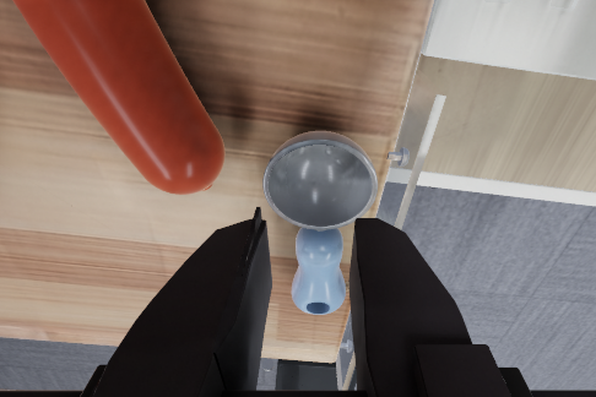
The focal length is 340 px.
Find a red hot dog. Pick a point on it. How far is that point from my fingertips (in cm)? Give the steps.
Where the fingertips would meet: at (310, 251), depth ≈ 8.6 cm
Red hot dog: at (156, 137), depth ≈ 9.1 cm
Ahead = object depth - fingertip depth = 9.1 - 8.6 = 0.5 cm
Right of the fingertips ≈ -4.1 cm
Down from the fingertips ≈ -3.0 cm
Distance = √(ahead² + right² + down²) = √(0.5² + (-4.1)² + (-3.0)²) = 5.1 cm
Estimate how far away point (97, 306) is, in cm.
17.2
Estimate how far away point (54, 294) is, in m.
0.166
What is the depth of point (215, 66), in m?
0.107
